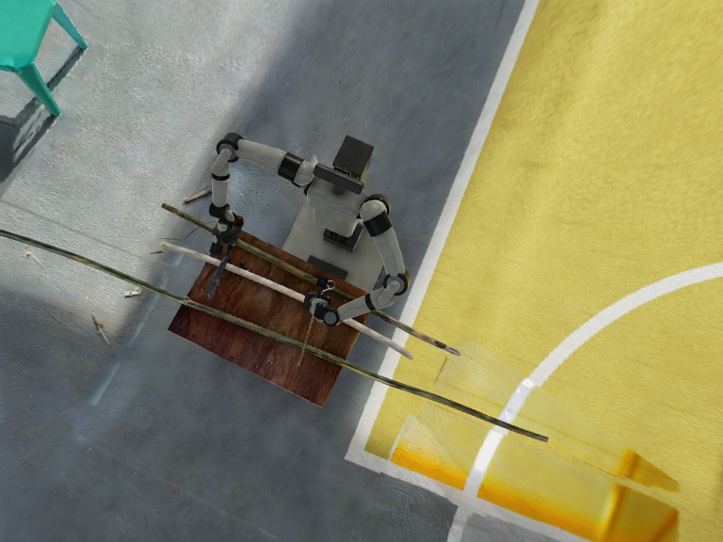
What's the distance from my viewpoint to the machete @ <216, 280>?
318 centimetres
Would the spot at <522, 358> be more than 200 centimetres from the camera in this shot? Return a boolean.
True
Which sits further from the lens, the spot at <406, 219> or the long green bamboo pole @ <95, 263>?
The spot at <406, 219>
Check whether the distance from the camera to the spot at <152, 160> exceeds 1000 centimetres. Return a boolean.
False
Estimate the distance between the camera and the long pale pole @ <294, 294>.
322 centimetres
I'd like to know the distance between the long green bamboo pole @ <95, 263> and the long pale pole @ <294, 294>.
81 centimetres
